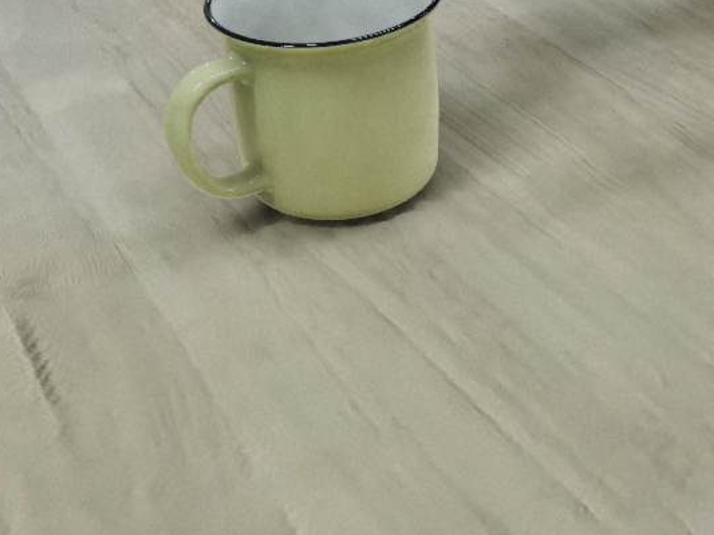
The distance from the camera to the yellow mug at (x=355, y=40) is 0.43 m.
From the lens, the spot at pixel (x=683, y=244) is about 0.45 m away.
Out of the spot at pixel (x=98, y=59) and the spot at pixel (x=643, y=217), the one further from the camera is the spot at pixel (x=98, y=59).
Between the spot at pixel (x=318, y=23) and the spot at pixel (x=79, y=491), the more distant from the lens is the spot at pixel (x=318, y=23).
Measured in 3D, the distance from the spot at pixel (x=643, y=217) to the yellow mug at (x=355, y=40) is 0.14 m.
